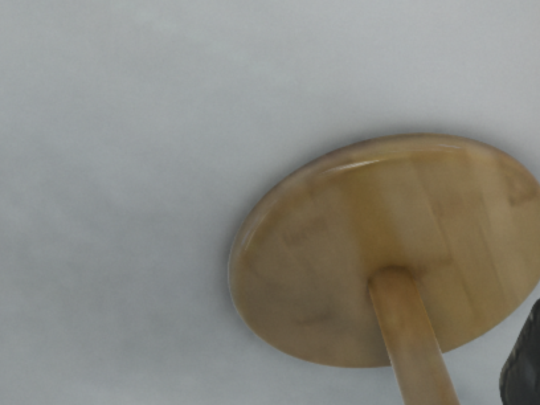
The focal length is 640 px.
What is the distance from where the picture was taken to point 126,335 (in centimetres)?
36.6

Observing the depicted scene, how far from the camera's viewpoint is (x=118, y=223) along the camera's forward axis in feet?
1.012

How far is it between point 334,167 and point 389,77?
4.5 centimetres

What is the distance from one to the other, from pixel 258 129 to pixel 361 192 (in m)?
0.055

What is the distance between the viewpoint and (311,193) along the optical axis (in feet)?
0.955

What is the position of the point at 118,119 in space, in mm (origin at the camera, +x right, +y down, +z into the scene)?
(-65, -35, 270)

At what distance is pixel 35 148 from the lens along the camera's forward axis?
10.82 inches

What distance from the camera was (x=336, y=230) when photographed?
308 mm

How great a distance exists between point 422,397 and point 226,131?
13.9cm

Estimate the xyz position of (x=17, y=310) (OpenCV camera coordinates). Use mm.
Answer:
(-139, 59, 342)

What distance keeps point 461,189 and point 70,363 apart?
24.3 cm

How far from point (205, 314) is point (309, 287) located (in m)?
0.065

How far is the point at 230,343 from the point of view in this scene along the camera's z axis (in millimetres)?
381

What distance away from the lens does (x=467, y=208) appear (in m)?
0.307

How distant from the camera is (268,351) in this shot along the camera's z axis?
389 mm

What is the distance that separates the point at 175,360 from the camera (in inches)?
15.21

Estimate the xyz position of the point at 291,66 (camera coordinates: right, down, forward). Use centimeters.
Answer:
(0.9, -5.5, 26.4)
